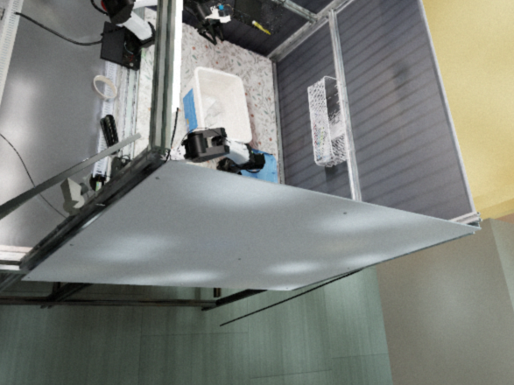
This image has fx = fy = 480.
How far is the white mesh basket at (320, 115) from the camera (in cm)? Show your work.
Actual size ≈ 39.3 cm
Opposite edges: (323, 77), (332, 166)
Apparent size = √((332 - 323)² + (166 - 77)²) = 89 px
Distance from the camera = focal length × actual size / apparent size = 480 × 39.3 / 89 = 212.0 cm
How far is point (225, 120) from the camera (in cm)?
216.0
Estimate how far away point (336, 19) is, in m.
2.31
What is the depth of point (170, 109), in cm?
88.6
